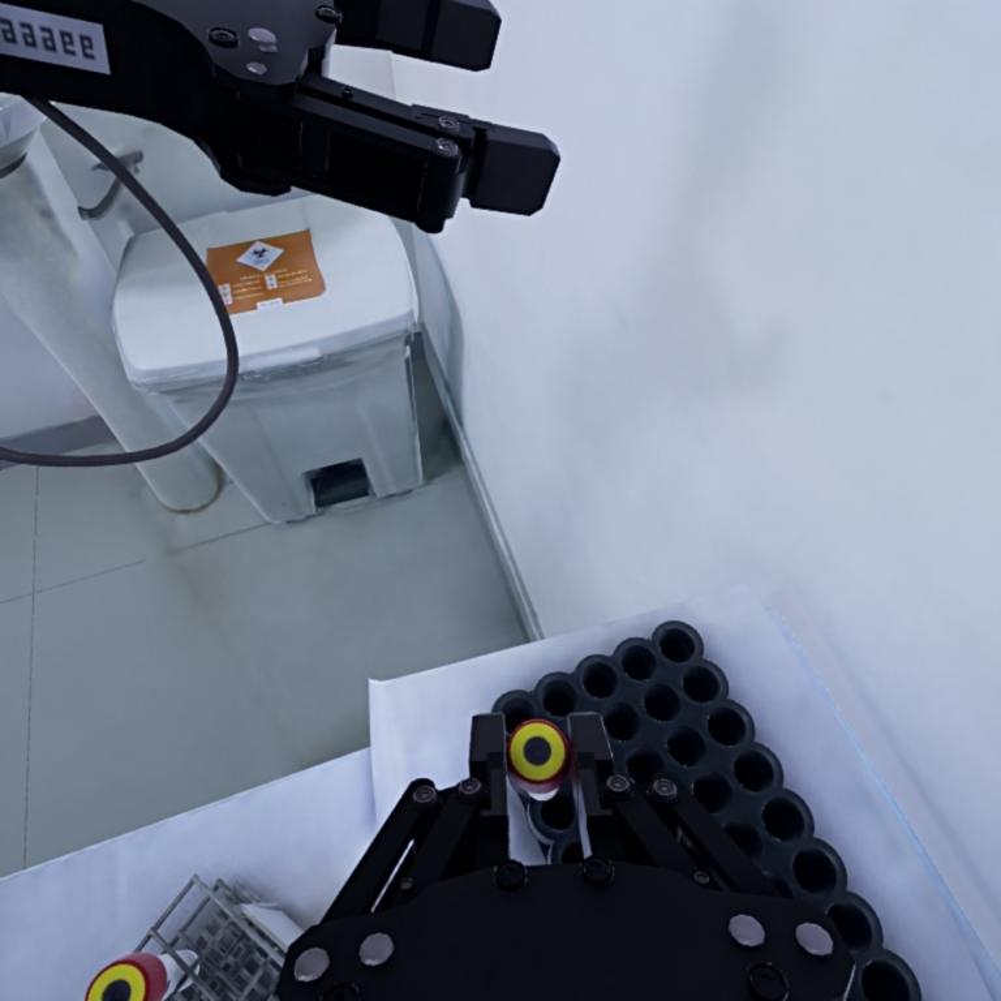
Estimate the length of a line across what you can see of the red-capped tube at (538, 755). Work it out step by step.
Real size ≈ 1.8 cm
Edges: (538, 719), (538, 793)
Size in pixels = 793 − 719 = 74 px
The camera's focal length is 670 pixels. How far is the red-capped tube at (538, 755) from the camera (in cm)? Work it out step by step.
Distance = focal length × real size ÷ size in pixels = 670 × 1.8 ÷ 74 = 16.3 cm
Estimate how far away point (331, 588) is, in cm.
118.3
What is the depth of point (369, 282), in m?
0.89
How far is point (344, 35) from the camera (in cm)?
19.9
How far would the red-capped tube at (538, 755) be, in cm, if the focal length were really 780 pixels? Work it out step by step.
Distance = focal length × real size ÷ size in pixels = 780 × 1.8 ÷ 74 = 19.0 cm
